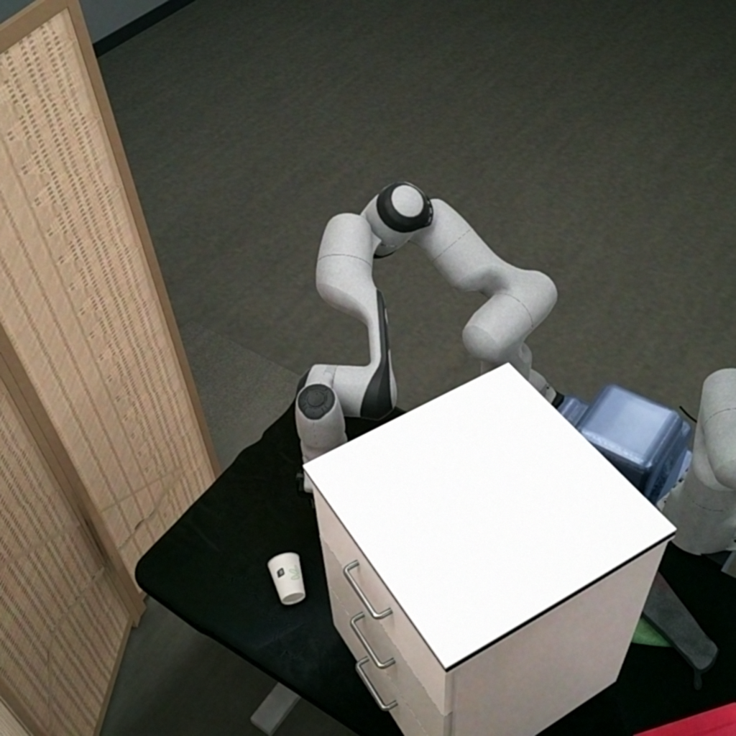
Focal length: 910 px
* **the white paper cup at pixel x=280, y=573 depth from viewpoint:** 1.87 m.
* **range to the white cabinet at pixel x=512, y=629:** 1.22 m.
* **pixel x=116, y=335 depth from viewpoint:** 2.18 m.
